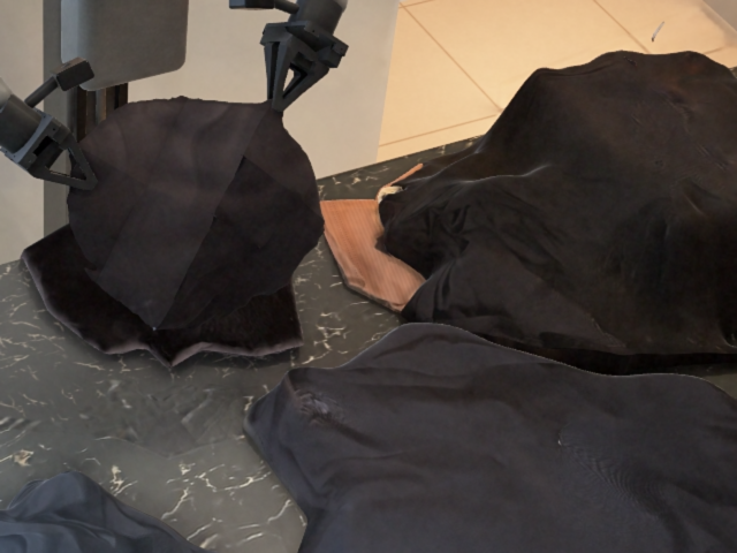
What's the camera depth reading for the spot at pixel x=603, y=154?
approximately 2.66 metres
What's the distance to the spot at pixel x=552, y=278 from the camera position?
approximately 2.59 metres
What is the Euclidean distance between the spot at pixel x=603, y=154 and the spot at pixel x=441, y=297?
approximately 0.30 metres
What's the camera depth reading for the spot at pixel x=485, y=398?
approximately 2.47 metres
Q: distance between the spot at pixel x=485, y=398 and the spot at pixel x=428, y=311?
approximately 0.18 metres
What's the z-distance of the spot at pixel x=441, y=297 from the camera?
approximately 2.60 metres
please estimate depth for the spot at pixel x=76, y=495
approximately 2.27 metres
